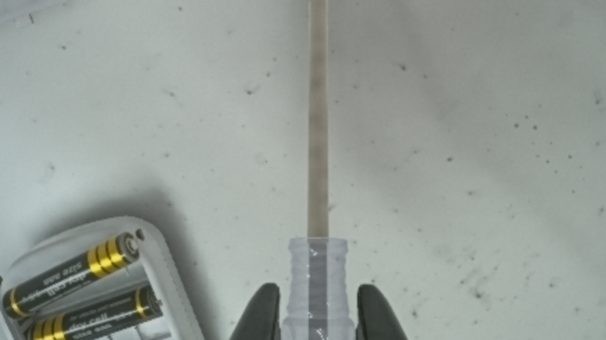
fingers-to-black battery at <114, 315> vertical offset, gripper frame - Down: 46mm
the battery at <34, 294> horizontal side vs hand - Left
jaw tips to the battery at <34, 294> forward along the tool axis - 26mm
the black battery at <114, 315> ahead of fingertips along the gripper's axis - 29mm
TCP lateral offset to the black battery at <114, 315> - Left: 66mm
